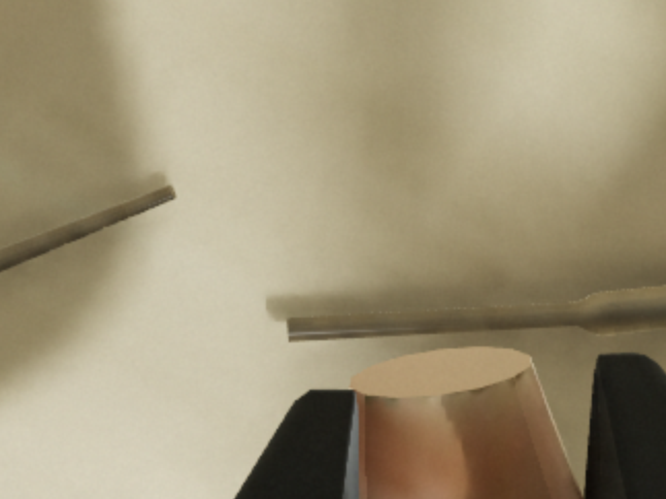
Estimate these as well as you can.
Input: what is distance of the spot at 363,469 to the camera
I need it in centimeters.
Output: Approx. 9.6 centimetres.
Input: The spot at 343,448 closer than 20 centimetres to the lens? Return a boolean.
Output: True
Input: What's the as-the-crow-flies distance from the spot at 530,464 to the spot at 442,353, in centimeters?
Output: Approx. 0.9 centimetres.
